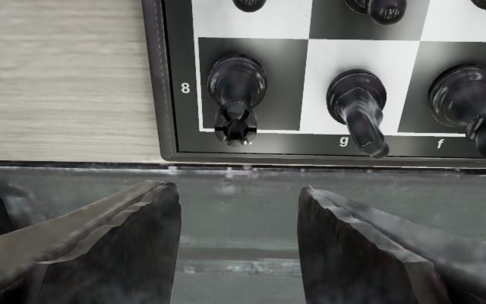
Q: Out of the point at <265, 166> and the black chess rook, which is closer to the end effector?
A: The black chess rook
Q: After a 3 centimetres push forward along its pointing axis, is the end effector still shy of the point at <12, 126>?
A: Yes
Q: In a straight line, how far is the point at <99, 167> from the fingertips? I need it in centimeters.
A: Approximately 10.3 centimetres
